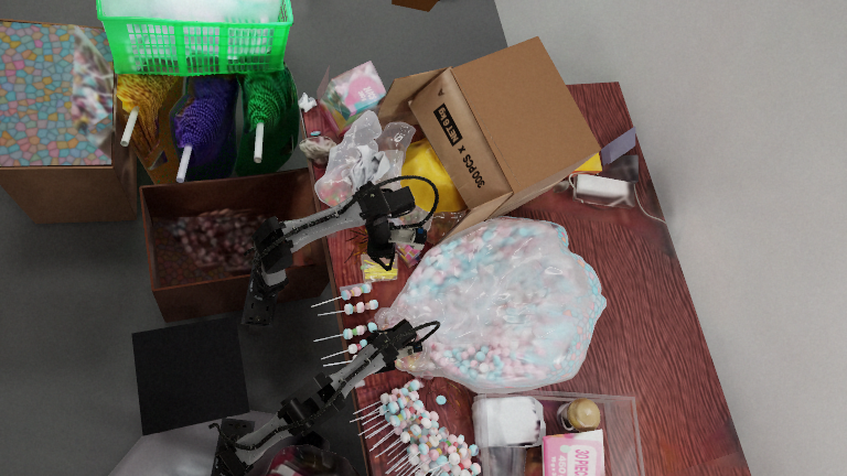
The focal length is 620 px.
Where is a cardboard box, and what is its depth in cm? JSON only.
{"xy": [489, 117], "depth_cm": 175.3}
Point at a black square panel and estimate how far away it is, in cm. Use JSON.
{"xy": [207, 364], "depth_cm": 189.5}
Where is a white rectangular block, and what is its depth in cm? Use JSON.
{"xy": [606, 191], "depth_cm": 216.8}
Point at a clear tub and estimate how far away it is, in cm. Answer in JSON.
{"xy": [618, 461], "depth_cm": 186.5}
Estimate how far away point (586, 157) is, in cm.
180.9
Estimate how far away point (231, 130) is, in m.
2.251
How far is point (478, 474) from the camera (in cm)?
172.8
